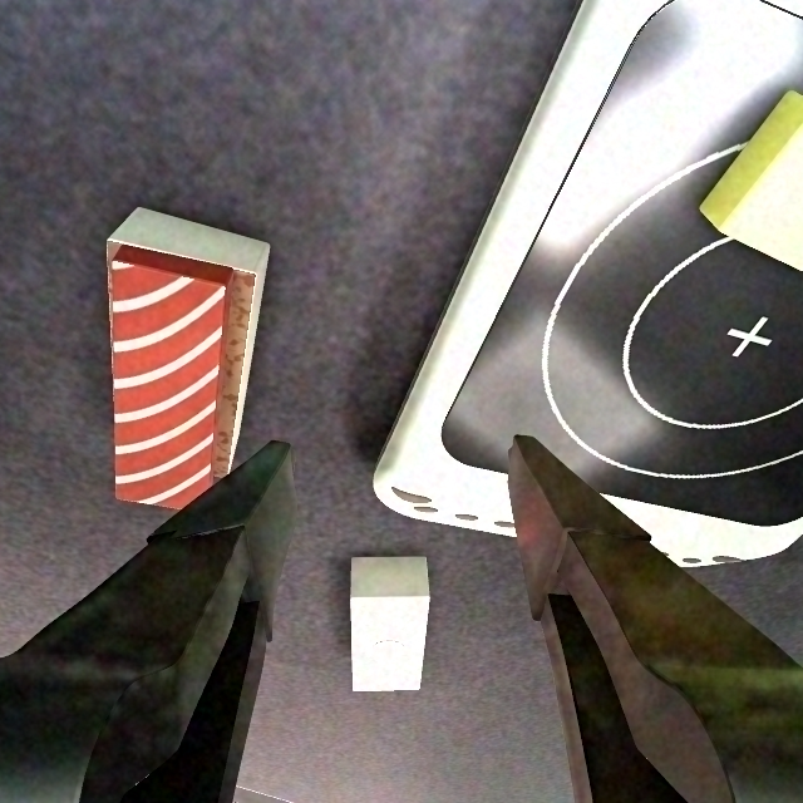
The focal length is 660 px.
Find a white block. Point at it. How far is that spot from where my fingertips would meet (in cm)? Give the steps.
Where the fingertips would meet: pixel (403, 448), depth: about 13.3 cm
White block: pixel (388, 632), depth: about 26.7 cm
Forward = object depth - fingertip depth = 26.7 - 13.3 = 13.4 cm
Right of the fingertips: about -0.6 cm
Down from the fingertips: about 8.5 cm
Distance = sqrt(forward^2 + right^2 + down^2) = sqrt(13.4^2 + (-0.6)^2 + 8.5^2) = 15.9 cm
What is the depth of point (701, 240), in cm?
14.6
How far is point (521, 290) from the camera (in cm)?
15.2
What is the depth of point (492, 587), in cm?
28.6
